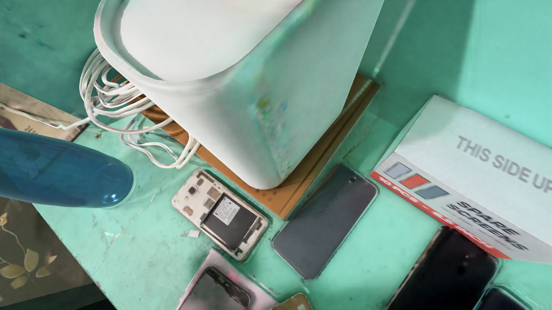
### How far into the scene is the white retail box at x=516, y=248, counting from the camera?
1) 40 cm
2) 15 cm
3) 9 cm
4) 25 cm
4

### hey which is further back, the blue plastic water bottle at x=80, y=185 or the surface at x=420, y=161
1) the blue plastic water bottle at x=80, y=185
2) the surface at x=420, y=161
1

### Is the surface at x=36, y=121 at less than 70 cm from the camera?
1) Yes
2) No
1

### Based on this photo, what's the distance between the blue plastic water bottle at x=80, y=185 and the surface at x=242, y=291?
1) 14 cm
2) 45 cm
3) 25 cm
3

### Could you estimate how far the surface at x=236, y=128 is from the camera?
1) 5 cm
2) 10 cm
2

### Which of the surface at x=495, y=303 and the surface at x=260, y=58 is the camera farther from?
1) the surface at x=495, y=303
2) the surface at x=260, y=58
1

### Depth estimate for the surface at x=449, y=204, please.
1) 7 cm
2) 11 cm
3) 26 cm
4) 17 cm
3

### Tell me the distance from the camera to the surface at x=242, y=291.
1) 30 cm
2) 19 cm
1

